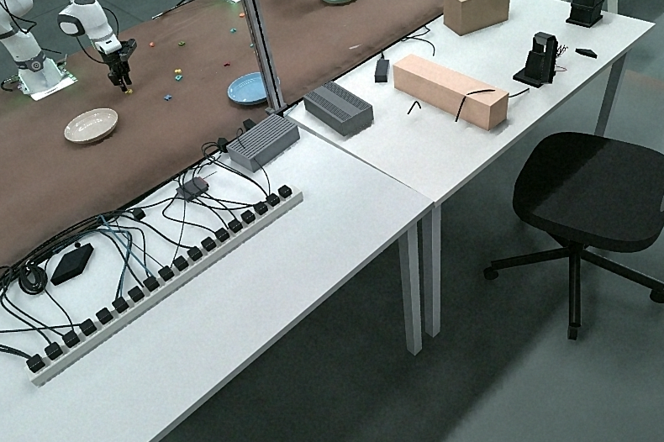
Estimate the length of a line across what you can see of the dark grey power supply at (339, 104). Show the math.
Physical size ≈ 14.2 cm
Edge pixels: (326, 124), (349, 91)
Size in the image = √((349 - 326)² + (124 - 91)²) = 40 px
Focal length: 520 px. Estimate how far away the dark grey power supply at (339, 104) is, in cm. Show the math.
Distance from the camera = focal length × physical size / size in the image = 520 × 14.2 / 40 = 184.6 cm
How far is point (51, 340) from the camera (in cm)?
130.7
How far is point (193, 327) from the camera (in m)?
1.27
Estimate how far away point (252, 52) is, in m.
2.20
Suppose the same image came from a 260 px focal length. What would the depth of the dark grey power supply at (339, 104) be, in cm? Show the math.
Distance from the camera = focal length × physical size / size in the image = 260 × 14.2 / 40 = 92.3 cm
